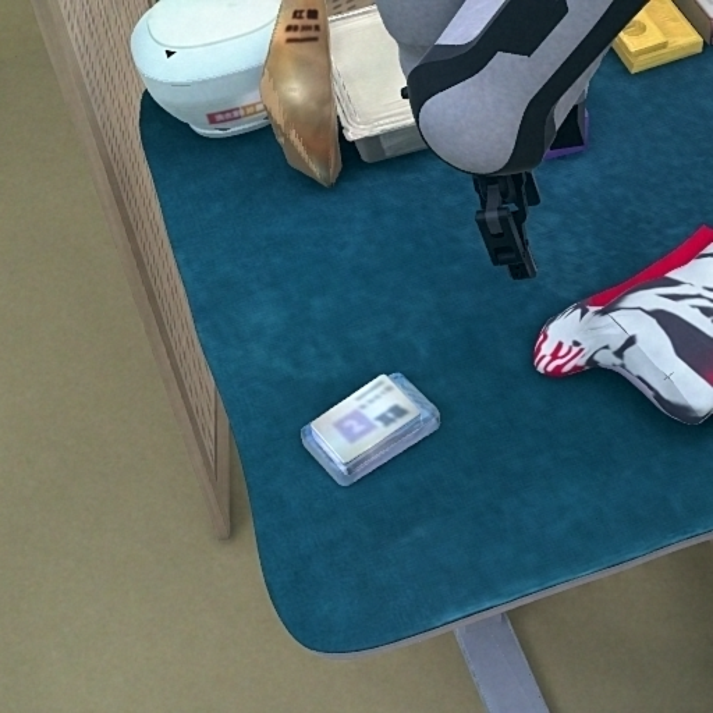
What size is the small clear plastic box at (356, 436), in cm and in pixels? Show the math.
Actual span ≈ 10.3 cm
Endpoints: (318, 462), (421, 393)
Apparent span = √((421 - 318)² + (462 - 393)²) = 124 px
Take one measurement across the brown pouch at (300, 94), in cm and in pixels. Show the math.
Actual span ≈ 6.9 cm
Endpoints: (260, 98), (335, 91)
Apparent span = √((335 - 260)² + (98 - 91)²) = 75 px
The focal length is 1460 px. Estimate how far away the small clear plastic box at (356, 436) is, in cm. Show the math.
Distance from the camera = focal length × actual span / apparent span = 1460 × 10.3 / 124 = 121.3 cm
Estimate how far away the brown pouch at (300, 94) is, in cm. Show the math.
Distance from the camera = focal length × actual span / apparent span = 1460 × 6.9 / 75 = 134.3 cm
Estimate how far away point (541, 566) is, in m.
1.116
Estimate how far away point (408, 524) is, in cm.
115.3
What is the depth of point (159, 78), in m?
1.376
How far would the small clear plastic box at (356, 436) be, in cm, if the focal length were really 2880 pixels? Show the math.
Distance from the camera = focal length × actual span / apparent span = 2880 × 10.3 / 124 = 239.2 cm
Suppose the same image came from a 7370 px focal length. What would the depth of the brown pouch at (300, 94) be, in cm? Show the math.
Distance from the camera = focal length × actual span / apparent span = 7370 × 6.9 / 75 = 678.0 cm
